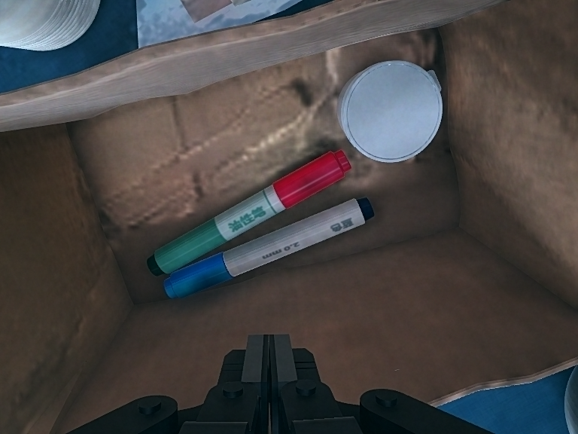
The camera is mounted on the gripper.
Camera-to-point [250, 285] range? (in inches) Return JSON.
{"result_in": 11.4}
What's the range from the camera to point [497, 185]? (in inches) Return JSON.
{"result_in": 9.1}
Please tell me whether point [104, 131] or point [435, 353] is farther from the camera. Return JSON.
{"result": "point [104, 131]"}
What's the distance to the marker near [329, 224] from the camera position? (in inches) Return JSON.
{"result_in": 10.8}
